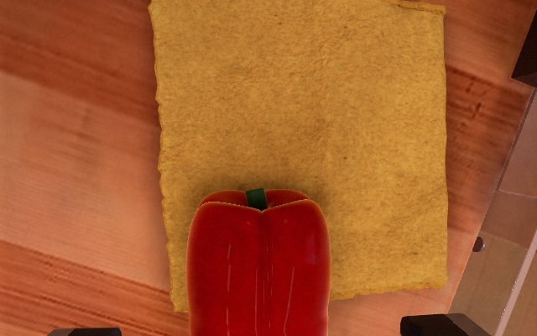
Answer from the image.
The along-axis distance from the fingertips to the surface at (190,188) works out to 4 centimeters.
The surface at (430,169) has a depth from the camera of 13 centimeters.
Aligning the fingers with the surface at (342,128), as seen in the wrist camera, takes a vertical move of 6 centimeters up.
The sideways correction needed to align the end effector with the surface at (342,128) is 3 centimeters right.
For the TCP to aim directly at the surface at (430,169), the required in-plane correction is 7 centimeters right and 4 centimeters up.
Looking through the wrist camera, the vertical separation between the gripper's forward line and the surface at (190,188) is 4 centimeters up.
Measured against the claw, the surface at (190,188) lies left.
